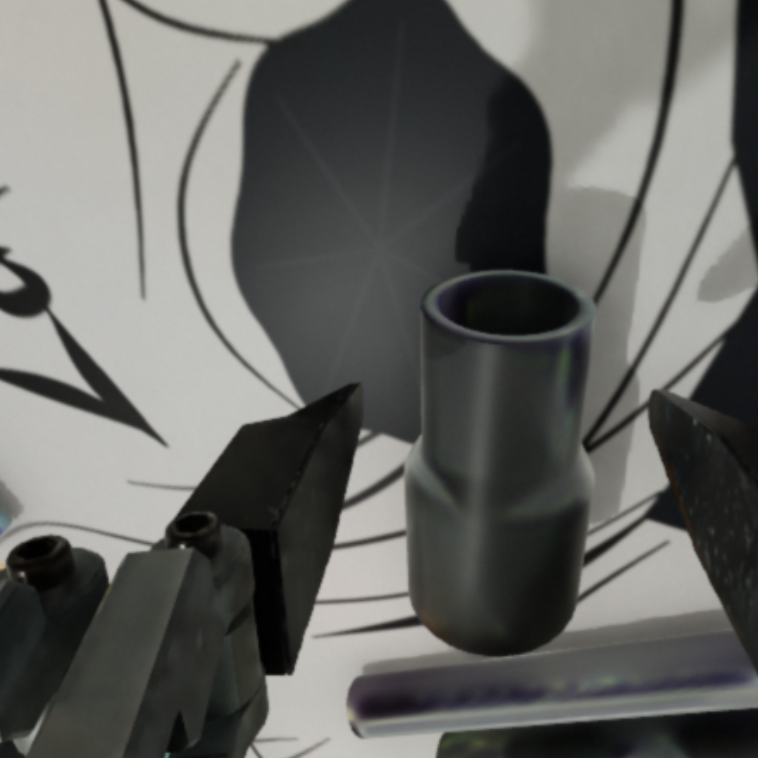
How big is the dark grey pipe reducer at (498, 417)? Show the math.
Physical span ≈ 8.6 cm
Endpoints: (497, 656), (500, 270)
Apparent span = sqrt((500 - 497)^2 + (656 - 270)^2) = 386 px
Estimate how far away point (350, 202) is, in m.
0.151
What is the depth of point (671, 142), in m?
0.132
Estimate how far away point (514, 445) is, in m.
0.129
